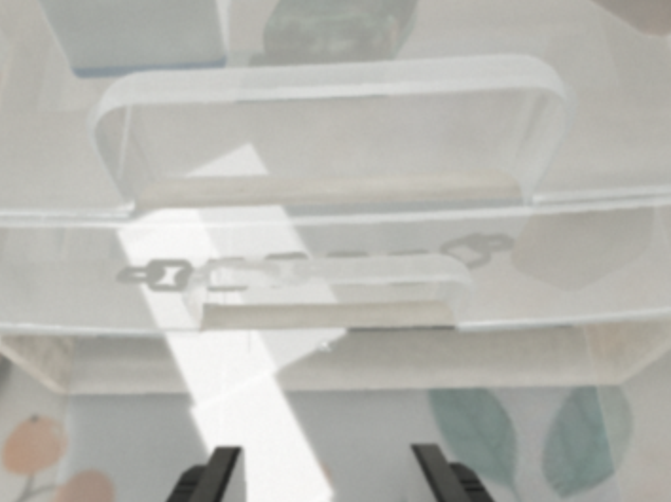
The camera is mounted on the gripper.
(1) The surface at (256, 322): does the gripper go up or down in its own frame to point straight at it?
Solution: Up
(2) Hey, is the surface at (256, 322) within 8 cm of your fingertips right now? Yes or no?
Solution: Yes
